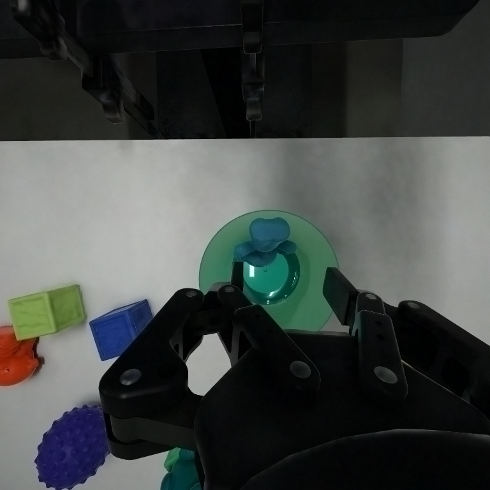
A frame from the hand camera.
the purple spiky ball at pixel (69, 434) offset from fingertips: 9.5 inches left; 9.4 inches down; 1.7 inches forward
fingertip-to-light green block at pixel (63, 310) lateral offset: 10.6 inches left
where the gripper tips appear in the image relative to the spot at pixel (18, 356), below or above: above
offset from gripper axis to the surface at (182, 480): 3.8 inches left; 10.2 inches down
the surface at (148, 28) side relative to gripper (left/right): left
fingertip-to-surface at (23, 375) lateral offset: 13.3 inches left
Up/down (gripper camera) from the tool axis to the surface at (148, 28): up
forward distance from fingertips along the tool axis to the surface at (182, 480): 0.3 inches
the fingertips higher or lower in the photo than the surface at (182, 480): higher
